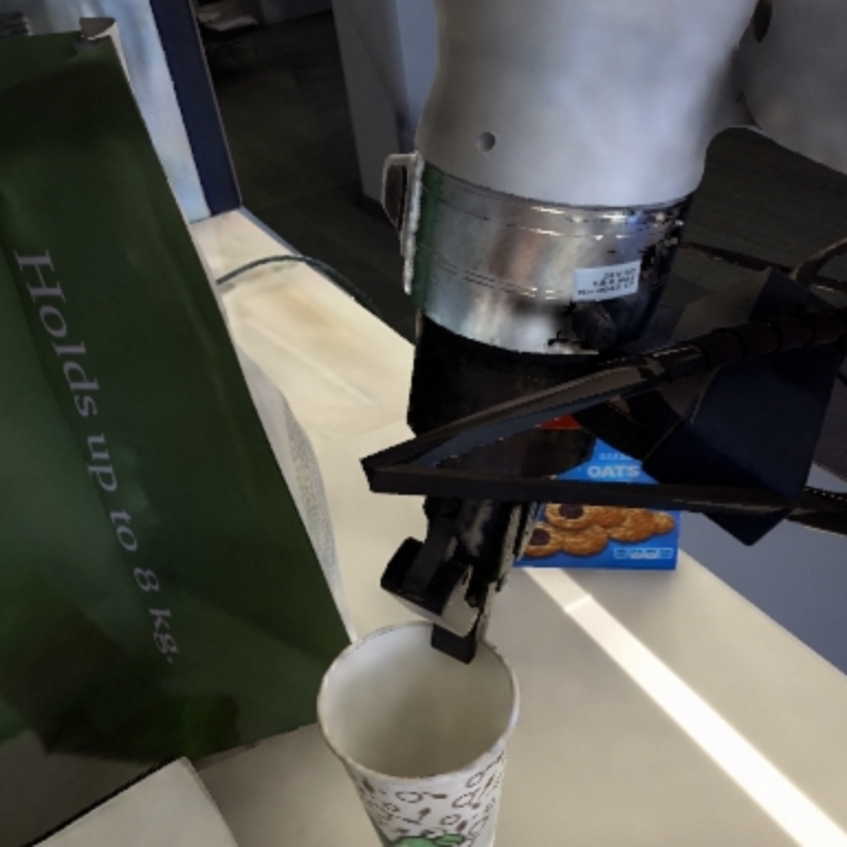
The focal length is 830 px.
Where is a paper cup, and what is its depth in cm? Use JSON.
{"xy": [381, 702], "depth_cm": 41.8}
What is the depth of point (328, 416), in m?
0.96
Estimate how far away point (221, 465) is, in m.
0.49
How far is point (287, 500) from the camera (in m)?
0.50
